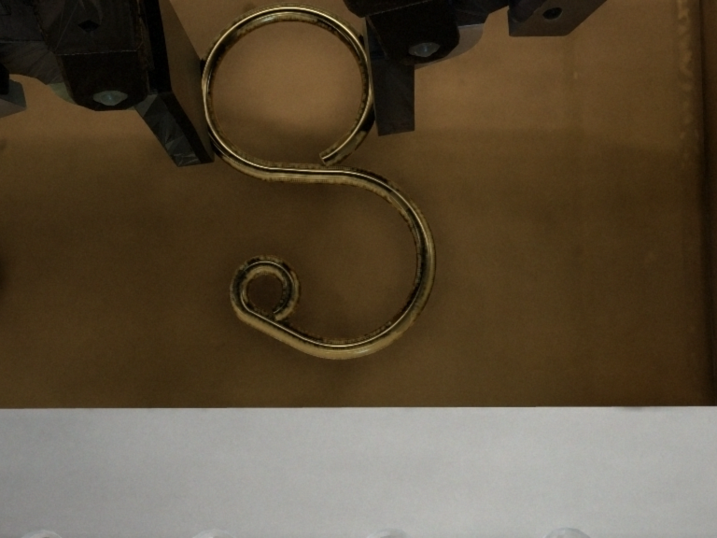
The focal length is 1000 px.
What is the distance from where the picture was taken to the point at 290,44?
226 millimetres

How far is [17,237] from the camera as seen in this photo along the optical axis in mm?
221

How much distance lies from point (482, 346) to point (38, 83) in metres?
0.12

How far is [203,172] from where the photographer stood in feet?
0.73

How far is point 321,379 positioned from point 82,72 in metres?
0.09

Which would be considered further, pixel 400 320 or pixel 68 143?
pixel 68 143

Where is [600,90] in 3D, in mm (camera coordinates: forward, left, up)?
(220, -54, 40)

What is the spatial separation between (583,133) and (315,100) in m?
0.06

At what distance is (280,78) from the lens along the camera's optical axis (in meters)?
0.23

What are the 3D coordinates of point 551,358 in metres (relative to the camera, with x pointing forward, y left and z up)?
(0.211, -0.041, -0.019)

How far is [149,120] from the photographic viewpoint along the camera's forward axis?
16.9cm

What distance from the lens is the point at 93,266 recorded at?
0.720 ft

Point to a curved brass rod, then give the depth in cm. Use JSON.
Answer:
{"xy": [258, 318], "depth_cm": 18.5}

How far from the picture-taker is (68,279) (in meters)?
0.22

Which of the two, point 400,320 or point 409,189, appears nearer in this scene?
point 400,320

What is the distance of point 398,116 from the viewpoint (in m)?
0.18

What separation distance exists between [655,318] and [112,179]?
123 mm
